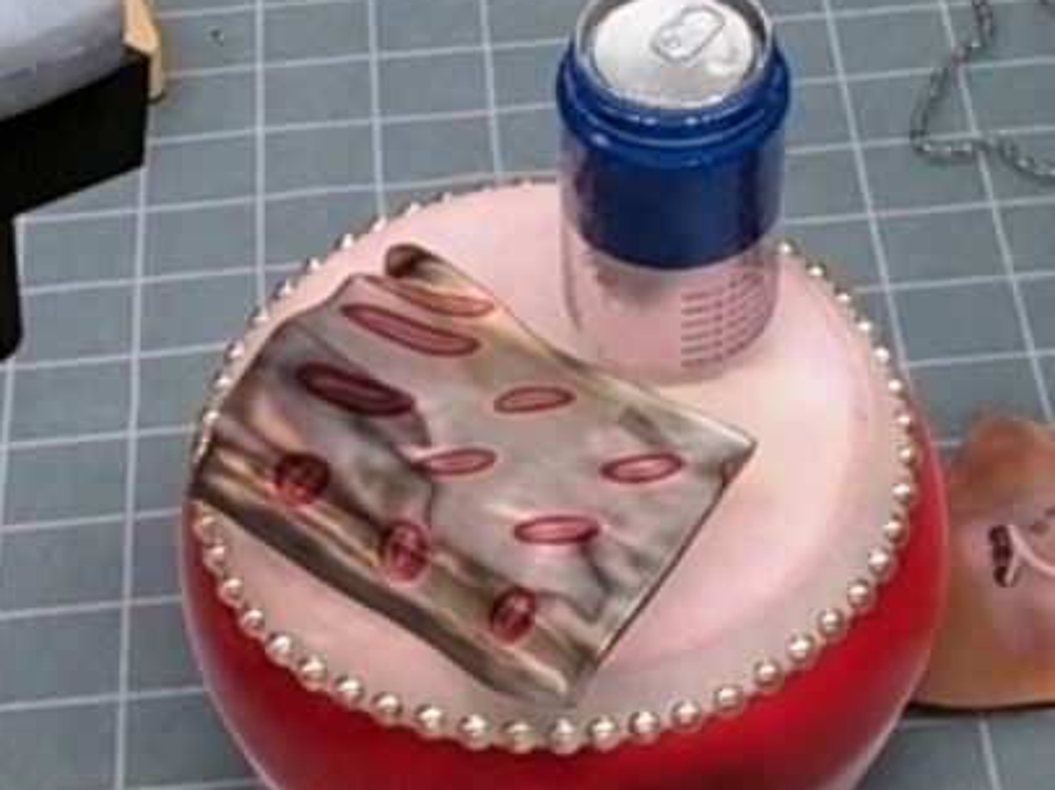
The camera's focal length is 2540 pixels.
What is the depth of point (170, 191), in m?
1.02
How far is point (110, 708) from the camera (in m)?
0.87
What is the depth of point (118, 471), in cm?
93.3
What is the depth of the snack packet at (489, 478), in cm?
72.1
